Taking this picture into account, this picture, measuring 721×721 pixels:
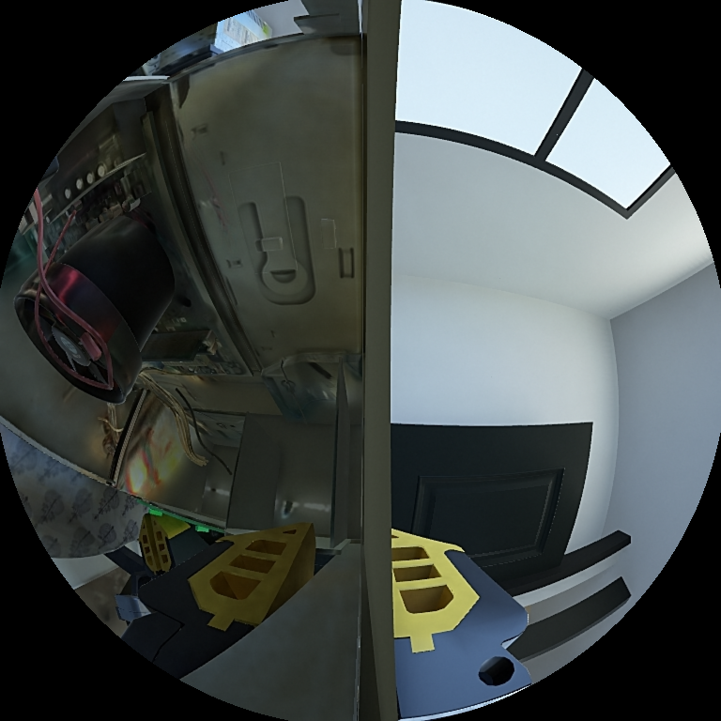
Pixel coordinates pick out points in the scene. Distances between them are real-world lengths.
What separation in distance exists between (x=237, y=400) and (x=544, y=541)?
1176mm

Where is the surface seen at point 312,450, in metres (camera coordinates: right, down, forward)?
(-0.059, 0.109, 0.291)

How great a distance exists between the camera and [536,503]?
67.6 centimetres

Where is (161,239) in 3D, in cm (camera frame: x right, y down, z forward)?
(-12.2, -7.4, 10.9)

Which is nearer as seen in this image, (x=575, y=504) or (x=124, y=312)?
(x=124, y=312)

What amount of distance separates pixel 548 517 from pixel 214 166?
1228mm

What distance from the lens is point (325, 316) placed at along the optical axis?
0.589 feet

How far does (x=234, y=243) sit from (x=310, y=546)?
159 mm

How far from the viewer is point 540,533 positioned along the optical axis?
65.8 centimetres

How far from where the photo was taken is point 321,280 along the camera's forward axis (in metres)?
0.154

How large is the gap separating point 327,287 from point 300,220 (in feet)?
0.161

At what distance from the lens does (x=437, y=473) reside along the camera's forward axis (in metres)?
0.724

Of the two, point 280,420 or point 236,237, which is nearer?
point 236,237

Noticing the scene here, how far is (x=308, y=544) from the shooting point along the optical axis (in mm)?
70

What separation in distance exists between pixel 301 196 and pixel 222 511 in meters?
0.326

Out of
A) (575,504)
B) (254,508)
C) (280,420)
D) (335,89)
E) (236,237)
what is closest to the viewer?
(335,89)

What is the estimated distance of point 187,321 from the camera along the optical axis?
0.542 ft

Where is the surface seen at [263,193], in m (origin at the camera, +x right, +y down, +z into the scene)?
(-0.051, -0.087, 0.106)

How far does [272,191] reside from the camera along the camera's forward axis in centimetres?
10.5

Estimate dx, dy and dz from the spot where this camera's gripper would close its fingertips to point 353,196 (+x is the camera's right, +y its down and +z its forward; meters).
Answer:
(0.003, -0.153, 0.028)

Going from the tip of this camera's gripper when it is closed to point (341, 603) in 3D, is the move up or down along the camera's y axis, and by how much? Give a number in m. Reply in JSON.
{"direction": "up", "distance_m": 0.017}

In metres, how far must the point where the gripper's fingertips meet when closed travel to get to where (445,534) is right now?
0.856

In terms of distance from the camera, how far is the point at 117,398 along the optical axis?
0.108 metres

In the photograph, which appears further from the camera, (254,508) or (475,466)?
(475,466)

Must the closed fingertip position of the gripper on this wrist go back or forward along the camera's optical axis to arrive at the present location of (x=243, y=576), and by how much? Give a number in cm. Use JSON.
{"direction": "back", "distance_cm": 4.4}

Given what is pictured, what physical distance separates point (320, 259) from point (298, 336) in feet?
0.240

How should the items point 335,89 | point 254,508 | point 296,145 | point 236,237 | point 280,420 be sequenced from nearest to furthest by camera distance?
point 335,89
point 296,145
point 236,237
point 254,508
point 280,420
